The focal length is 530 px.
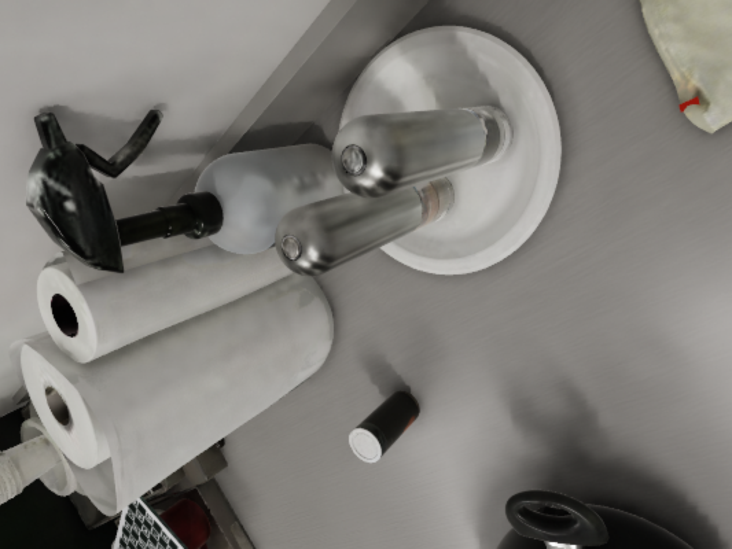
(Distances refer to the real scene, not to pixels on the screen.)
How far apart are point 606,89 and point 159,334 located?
44.7 cm

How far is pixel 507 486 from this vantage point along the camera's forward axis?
1.911ft

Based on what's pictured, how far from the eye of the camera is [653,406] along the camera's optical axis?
0.473m

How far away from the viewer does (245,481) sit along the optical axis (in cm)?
85.9

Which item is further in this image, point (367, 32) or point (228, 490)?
point (228, 490)

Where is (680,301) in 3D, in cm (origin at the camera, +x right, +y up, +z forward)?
(26.0, -2.2, 43.7)

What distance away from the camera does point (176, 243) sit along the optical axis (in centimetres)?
49.6

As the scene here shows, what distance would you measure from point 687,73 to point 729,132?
54 millimetres

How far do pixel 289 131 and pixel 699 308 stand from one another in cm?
42.2

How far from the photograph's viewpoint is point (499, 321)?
53.2 cm

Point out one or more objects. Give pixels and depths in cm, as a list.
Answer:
- thick white paper towel roll [102,433]: 47.2 cm
- spray bottle [58,194]: 35.1 cm

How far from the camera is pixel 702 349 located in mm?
438

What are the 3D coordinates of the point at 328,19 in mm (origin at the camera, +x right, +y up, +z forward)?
(-30, 206, 427)

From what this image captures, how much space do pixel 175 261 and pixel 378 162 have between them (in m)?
0.266

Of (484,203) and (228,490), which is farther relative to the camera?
(228,490)

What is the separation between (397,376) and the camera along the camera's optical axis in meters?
0.623

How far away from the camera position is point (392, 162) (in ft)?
1.001

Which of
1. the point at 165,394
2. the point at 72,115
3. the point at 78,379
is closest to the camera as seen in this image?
the point at 72,115
